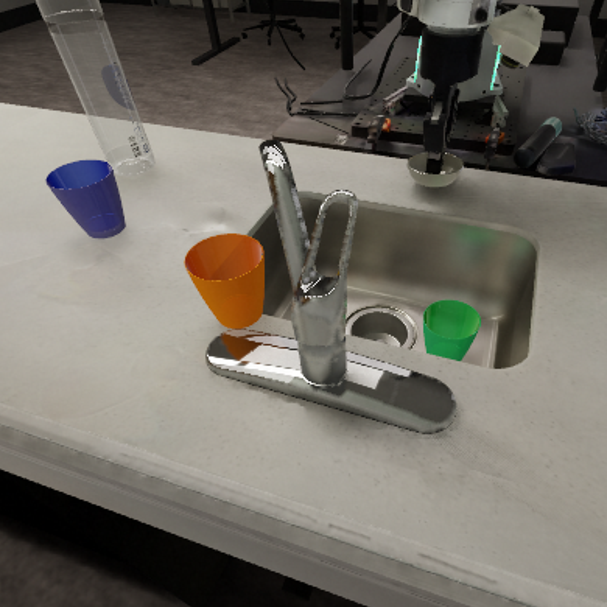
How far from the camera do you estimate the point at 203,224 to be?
636 mm

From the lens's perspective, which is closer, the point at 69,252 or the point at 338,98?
the point at 69,252

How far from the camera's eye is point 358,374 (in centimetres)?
39.3

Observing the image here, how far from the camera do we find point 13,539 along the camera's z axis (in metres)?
1.190

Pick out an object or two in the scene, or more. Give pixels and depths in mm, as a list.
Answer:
- blue cup [98, 198]: 584 mm
- faucet [316, 372]: 375 mm
- clear water bottle [95, 92]: 672 mm
- orange cup [217, 271]: 488 mm
- black cylinder [525, 161]: 715 mm
- green cup [453, 330]: 614 mm

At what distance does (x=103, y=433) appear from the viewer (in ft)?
1.287

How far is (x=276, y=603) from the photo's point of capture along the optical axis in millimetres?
989

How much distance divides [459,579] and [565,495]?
17.1cm

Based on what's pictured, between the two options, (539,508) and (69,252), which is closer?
(539,508)

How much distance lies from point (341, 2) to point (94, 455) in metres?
1.102

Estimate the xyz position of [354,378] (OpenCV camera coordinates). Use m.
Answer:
(0.050, 0.074, 0.389)

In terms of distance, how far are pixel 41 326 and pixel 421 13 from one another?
55.9cm

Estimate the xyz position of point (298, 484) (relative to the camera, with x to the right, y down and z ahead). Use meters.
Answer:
(-0.003, 0.152, 0.335)

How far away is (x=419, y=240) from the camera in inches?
25.90

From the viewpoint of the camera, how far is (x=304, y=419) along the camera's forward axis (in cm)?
38.1

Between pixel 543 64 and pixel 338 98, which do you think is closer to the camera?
pixel 338 98

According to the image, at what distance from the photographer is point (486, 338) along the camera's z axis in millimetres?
631

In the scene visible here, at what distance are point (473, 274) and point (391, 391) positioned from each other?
0.357 metres
